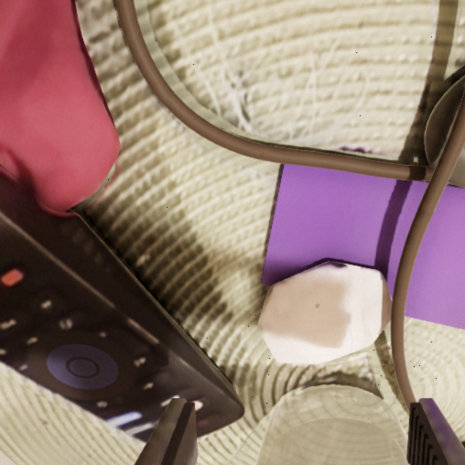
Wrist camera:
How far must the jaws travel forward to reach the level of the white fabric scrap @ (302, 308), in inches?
1.6 in forward.

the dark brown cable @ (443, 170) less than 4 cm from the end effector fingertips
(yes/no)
no

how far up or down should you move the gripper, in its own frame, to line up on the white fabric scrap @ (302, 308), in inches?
Shift 0.8 in up.

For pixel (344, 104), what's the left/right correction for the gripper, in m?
For pixel (344, 104): 0.014 m right.

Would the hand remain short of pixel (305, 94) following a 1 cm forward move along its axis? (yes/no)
yes

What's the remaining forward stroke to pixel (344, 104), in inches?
It's 0.9 in.

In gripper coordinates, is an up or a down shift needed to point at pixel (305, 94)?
The gripper should go up.

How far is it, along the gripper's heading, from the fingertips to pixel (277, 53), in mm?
Something like 19 mm.

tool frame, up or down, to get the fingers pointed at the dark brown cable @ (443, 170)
The gripper should go up.

